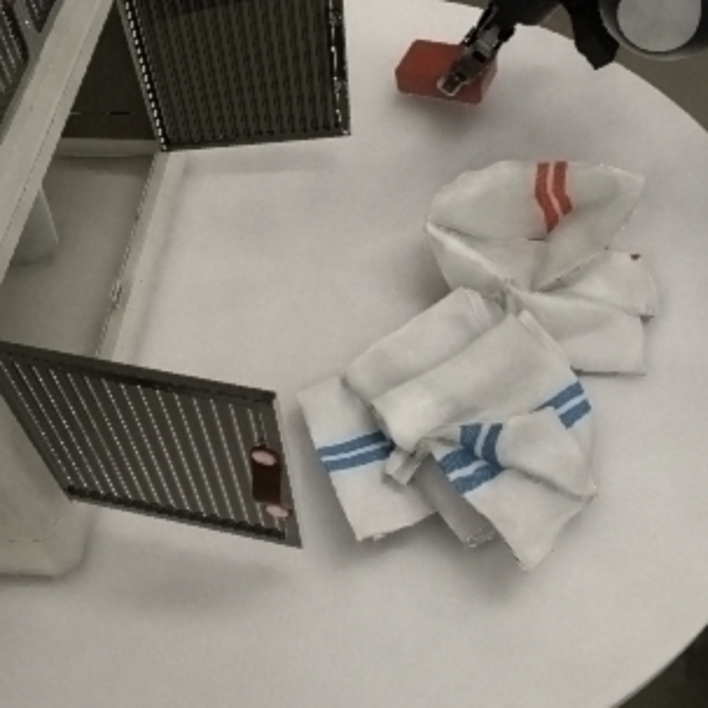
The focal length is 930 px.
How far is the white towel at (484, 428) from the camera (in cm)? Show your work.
True size ~ 16.1 cm
Edges: (443, 362), (555, 540)
Size in pixels = sqrt((555 - 443)**2 + (540 - 362)**2) = 210 px
Distance from the camera = focal length * true size / size in pixels = 930 * 16.1 / 210 = 71.3 cm
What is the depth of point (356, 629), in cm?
68.5
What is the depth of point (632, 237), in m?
0.916
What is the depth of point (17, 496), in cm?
62.3
